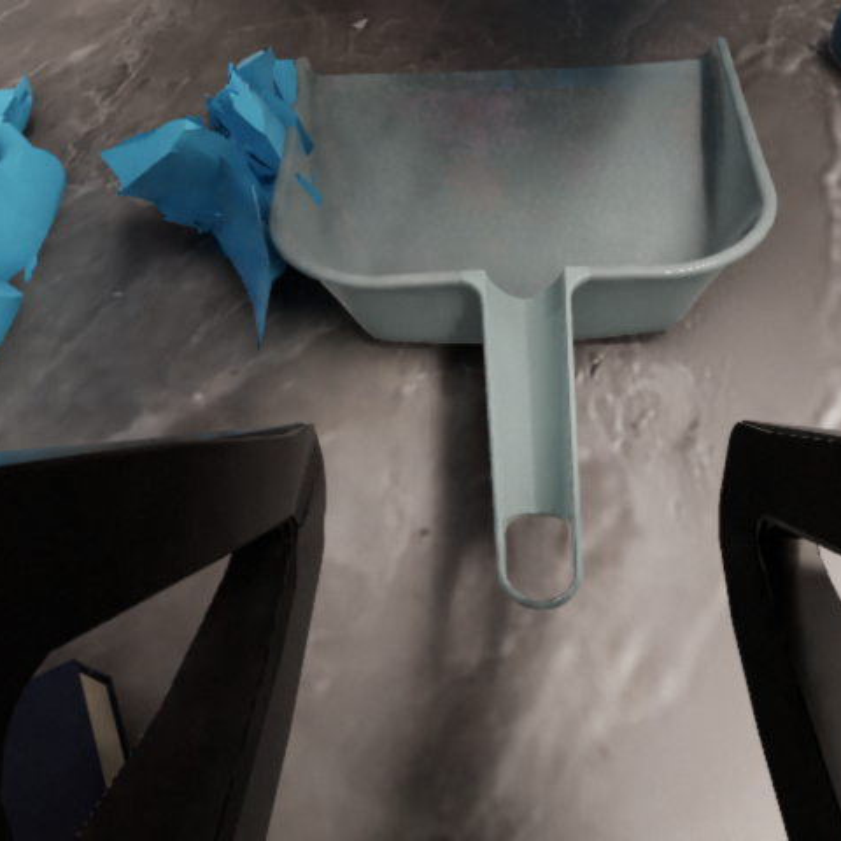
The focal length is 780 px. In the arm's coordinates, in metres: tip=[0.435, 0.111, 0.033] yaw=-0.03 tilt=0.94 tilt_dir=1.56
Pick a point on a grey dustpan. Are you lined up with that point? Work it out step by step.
Grey dustpan: pixel (496, 179)
Going straight down, the gripper lands at: (519, 594)
Error right in the picture ≈ -0.005 m
Error up in the picture ≈ 0.129 m
Picture right, in the arm's axes = (cos(yaw), sin(yaw)) = (cos(-0.03), sin(-0.03)) = (1.000, -0.030)
Picture up, in the arm's axes = (-sin(yaw), cos(yaw)) = (0.030, 1.000)
Move = error right · picture right + error up · picture up = -0.005 · (1.000, -0.030) + 0.129 · (0.030, 1.000) = (-0.001, 0.129) m
Target = tip + move = (0.435, 0.111) + (-0.001, 0.129) = (0.434, 0.240) m
Length of the move = √((-0.001)² + 0.129²) = 0.129 m
Lined up (within 0.02 m)? 0.129 ≥ 0.02, so no
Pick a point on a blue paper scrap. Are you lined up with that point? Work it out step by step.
Blue paper scrap: pixel (193, 176)
Going straight down, the gripper lands at: (519, 594)
Error right in the picture ≈ -0.070 m
Error up in the picture ≈ 0.092 m
Picture right, in the arm's axes = (cos(yaw), sin(yaw)) = (cos(-0.03), sin(-0.03)) = (1.000, -0.030)
Picture up, in the arm's axes = (-sin(yaw), cos(yaw)) = (0.030, 1.000)
Move = error right · picture right + error up · picture up = -0.070 · (1.000, -0.030) + 0.092 · (0.030, 1.000) = (-0.067, 0.094) m
Target = tip + move = (0.435, 0.111) + (-0.067, 0.094) = (0.368, 0.205) m
Length of the move = √((-0.067)² + 0.094²) = 0.115 m
Lined up (within 0.02 m)? 0.115 ≥ 0.02, so no
